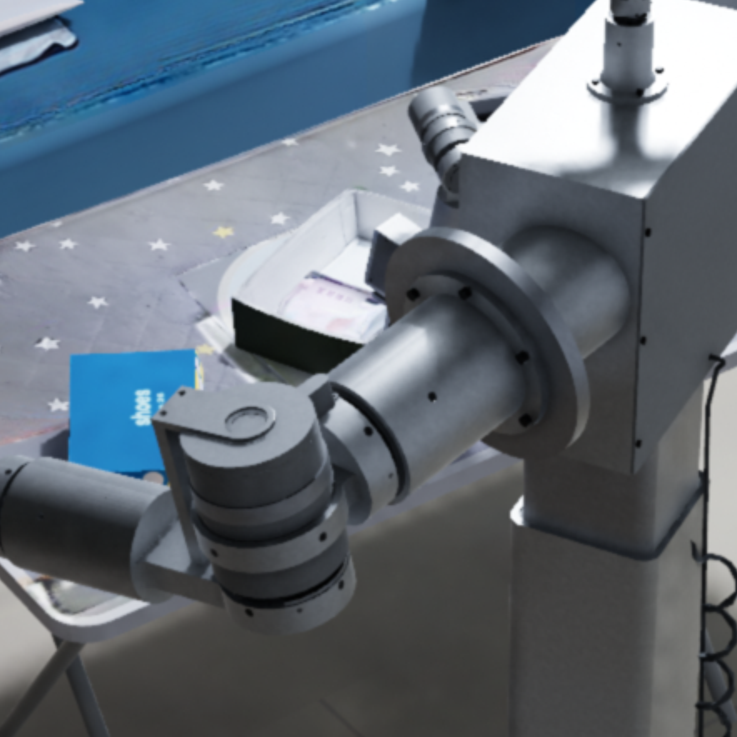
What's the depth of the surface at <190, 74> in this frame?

Approximately 16.3 ft.

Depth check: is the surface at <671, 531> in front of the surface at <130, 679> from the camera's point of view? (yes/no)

yes

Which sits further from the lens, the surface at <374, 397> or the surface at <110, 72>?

I'd go with the surface at <110, 72>.

